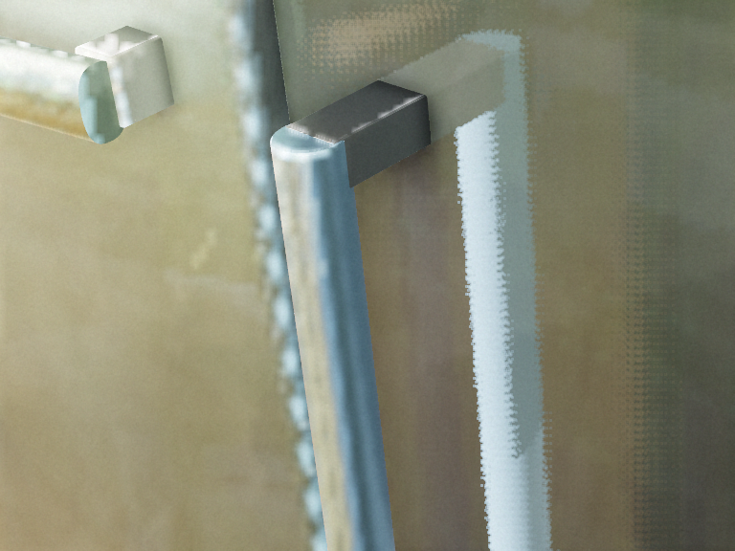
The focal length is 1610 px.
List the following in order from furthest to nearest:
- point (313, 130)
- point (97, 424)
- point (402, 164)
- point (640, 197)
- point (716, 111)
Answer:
point (97, 424) → point (402, 164) → point (313, 130) → point (640, 197) → point (716, 111)

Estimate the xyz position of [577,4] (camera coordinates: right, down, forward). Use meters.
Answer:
(0.037, -0.048, 0.286)

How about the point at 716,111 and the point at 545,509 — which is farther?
the point at 545,509

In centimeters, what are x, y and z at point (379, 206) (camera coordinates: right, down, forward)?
(0.3, -1.5, 35.3)

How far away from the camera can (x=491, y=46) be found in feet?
1.004

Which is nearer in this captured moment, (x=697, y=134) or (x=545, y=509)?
(x=697, y=134)

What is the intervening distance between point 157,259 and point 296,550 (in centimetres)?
8.7

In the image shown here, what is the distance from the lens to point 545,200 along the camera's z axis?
31.4cm

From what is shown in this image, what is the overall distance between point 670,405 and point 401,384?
0.265 ft

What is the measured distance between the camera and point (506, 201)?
32.2 cm

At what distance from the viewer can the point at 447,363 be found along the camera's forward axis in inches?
14.17

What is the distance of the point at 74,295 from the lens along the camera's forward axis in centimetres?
46.1

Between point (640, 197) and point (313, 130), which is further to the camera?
point (313, 130)

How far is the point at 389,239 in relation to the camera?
0.355 metres

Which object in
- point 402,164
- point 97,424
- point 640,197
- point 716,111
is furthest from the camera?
point 97,424

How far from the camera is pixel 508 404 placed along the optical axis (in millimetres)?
350

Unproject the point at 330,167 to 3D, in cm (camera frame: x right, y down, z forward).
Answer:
(-0.7, -2.1, 31.1)

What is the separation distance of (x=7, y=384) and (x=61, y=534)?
2.36 inches

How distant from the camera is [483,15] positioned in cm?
30.4

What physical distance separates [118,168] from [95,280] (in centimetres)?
4.9

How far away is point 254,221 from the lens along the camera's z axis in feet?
1.226

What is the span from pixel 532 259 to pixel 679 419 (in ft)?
0.141

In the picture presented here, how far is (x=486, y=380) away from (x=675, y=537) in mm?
53
